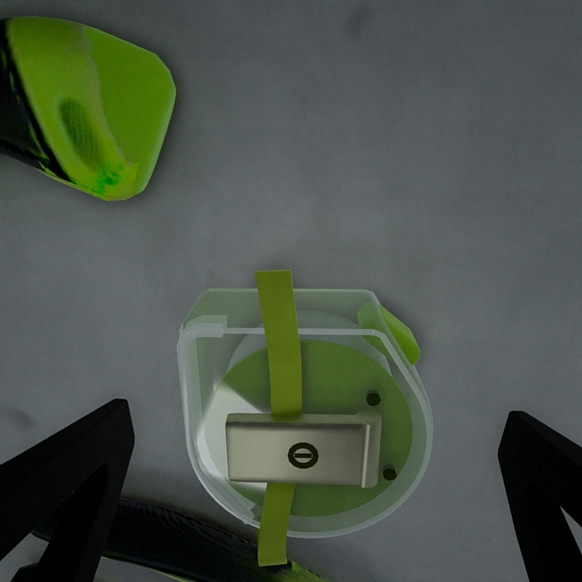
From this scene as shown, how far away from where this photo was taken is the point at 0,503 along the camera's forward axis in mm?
68

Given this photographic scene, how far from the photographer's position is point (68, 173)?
10.1cm

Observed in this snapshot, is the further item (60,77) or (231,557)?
(231,557)

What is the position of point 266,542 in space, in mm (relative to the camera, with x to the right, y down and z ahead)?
(-6, 63, 118)

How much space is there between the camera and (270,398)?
4.19 inches

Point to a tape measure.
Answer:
[323,435]

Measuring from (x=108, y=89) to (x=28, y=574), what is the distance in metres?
0.159

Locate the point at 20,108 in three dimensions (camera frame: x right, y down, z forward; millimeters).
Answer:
(-55, -37, 95)

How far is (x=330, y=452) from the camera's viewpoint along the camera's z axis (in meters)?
0.108

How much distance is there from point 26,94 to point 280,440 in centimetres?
9.1

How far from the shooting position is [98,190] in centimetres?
10.4

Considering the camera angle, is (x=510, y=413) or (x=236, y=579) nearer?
(x=510, y=413)

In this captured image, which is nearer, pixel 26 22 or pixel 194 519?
pixel 26 22

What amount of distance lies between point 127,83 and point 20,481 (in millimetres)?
75

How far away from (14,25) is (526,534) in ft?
0.473

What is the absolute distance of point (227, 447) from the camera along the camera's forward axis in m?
0.109

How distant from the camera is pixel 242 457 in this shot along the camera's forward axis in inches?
4.33

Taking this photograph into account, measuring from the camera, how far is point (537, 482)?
0.298 ft
